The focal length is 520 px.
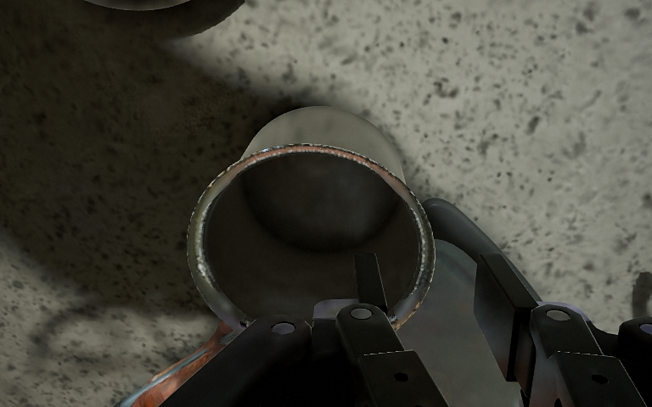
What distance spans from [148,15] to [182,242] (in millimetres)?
129

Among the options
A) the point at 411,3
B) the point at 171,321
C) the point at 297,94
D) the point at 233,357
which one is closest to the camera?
the point at 233,357

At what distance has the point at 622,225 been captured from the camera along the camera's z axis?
294mm

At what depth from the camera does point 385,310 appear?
0.427 feet

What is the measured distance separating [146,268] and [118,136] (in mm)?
86

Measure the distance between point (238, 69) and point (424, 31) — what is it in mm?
94

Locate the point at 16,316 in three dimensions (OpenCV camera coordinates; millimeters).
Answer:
(-206, 75, 348)

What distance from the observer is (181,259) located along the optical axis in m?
0.320

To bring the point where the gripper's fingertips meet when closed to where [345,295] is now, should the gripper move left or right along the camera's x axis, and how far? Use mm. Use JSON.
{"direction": "left", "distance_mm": 22}

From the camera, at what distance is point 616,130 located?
27.0 cm

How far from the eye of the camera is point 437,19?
0.251m

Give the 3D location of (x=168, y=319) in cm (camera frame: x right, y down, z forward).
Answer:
(-10.3, 7.6, 34.2)

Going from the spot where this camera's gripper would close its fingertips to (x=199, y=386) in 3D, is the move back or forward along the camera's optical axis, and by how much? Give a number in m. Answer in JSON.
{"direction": "back", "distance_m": 0.072}

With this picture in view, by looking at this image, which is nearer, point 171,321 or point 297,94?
point 297,94

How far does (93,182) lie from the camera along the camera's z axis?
30.0 cm

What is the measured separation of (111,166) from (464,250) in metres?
0.205

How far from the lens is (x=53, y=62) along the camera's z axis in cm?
27.0

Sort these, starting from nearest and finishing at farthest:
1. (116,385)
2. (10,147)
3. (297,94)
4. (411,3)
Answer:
(411,3) → (297,94) → (10,147) → (116,385)

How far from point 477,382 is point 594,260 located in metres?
0.108

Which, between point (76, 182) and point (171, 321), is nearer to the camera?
point (76, 182)

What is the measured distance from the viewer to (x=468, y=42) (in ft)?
0.835

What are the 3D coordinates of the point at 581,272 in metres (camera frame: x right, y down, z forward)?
(0.151, 0.041, 0.309)

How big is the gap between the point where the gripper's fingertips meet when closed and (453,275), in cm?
14.3

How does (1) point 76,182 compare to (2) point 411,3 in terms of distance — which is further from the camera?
(1) point 76,182

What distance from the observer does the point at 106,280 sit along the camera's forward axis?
0.330 meters

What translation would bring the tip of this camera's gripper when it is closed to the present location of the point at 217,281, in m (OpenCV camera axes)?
(-0.081, 0.010, 0.067)

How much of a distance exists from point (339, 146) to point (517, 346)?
111 millimetres
